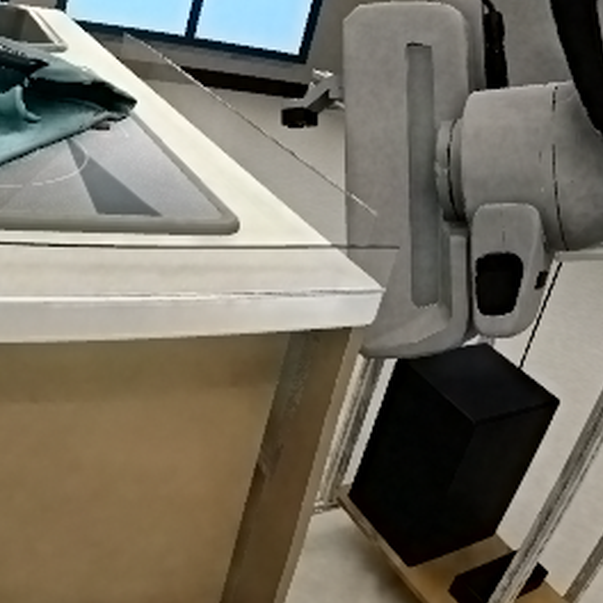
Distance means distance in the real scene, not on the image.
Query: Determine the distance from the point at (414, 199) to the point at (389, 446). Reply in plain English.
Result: The direct distance between the point at (414, 199) and the point at (389, 446) works out to 0.642 metres.
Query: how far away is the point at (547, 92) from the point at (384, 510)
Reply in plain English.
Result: Going straight from the point at (384, 510) to the point at (547, 92) covers 0.764 metres.
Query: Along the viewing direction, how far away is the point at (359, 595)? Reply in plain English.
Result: From the lens, the point at (359, 595) is about 0.988 metres away.
